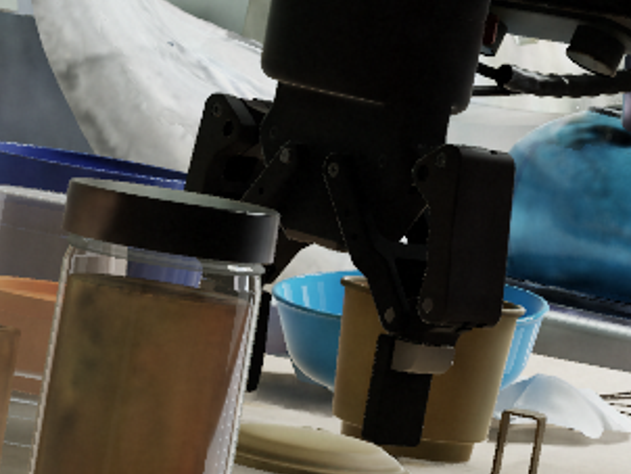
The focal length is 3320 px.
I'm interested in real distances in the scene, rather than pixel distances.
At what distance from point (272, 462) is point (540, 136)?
1002 millimetres

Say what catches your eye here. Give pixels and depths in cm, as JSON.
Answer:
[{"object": "jar", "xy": [182, 378], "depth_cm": 77.4}]

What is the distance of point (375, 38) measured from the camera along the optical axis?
3.626ft

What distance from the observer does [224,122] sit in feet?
3.870

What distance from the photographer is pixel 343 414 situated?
1.229 metres

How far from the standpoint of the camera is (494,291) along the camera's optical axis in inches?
43.10

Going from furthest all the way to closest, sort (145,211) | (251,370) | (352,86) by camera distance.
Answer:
1. (251,370)
2. (352,86)
3. (145,211)

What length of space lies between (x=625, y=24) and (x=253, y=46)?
1.886ft

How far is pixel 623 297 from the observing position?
2.062 metres

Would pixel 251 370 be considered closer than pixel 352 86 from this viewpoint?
No

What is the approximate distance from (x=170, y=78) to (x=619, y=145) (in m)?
0.537

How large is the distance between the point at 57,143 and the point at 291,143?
0.499 meters

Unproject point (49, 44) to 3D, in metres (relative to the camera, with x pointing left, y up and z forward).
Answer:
(0.127, 0.092, 1.588)

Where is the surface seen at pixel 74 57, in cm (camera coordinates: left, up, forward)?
(11.5, 8.5, 158.5)

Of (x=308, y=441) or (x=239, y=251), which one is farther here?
(x=308, y=441)

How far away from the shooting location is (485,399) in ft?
4.026

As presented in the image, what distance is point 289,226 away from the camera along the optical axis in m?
1.149

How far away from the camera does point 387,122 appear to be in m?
1.115
